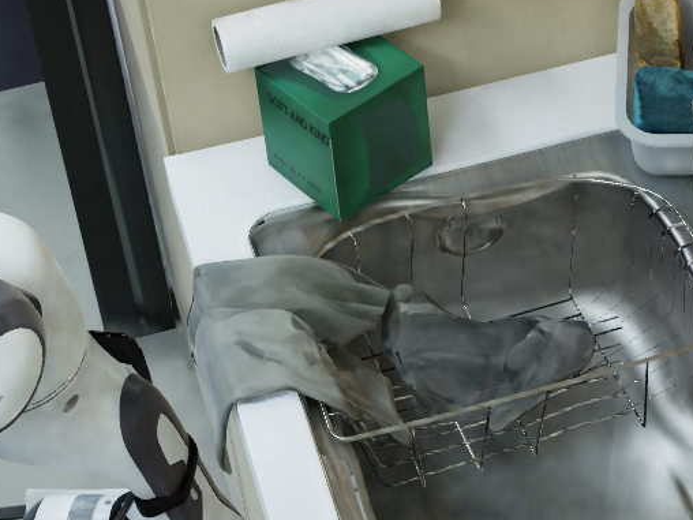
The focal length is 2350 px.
Prompt: Let me know the depth of the green tissue box at column 340, row 135.
Response: Approximately 2.20 metres

Prompt: Checking: how far is the silver wire sink rack at column 399, row 427 from my camera right now?
Response: Approximately 2.06 metres

Prompt: Work out how far the white paper towel roll at column 288, row 32 is from the camera's viewpoint.
Response: Approximately 2.23 metres

Prompt: Calculate the distance from the white paper towel roll at column 288, row 32 to the point at column 426, row 389.
Response: Approximately 0.36 metres

Prompt: distance camera the point at column 426, row 389
Response: Approximately 2.21 metres

Prompt: Tell me the distance from the camera to the point at column 292, row 0.
Response: Approximately 2.25 metres

Prompt: What's the range from the camera to the point at column 373, row 380?
Response: Approximately 2.20 metres

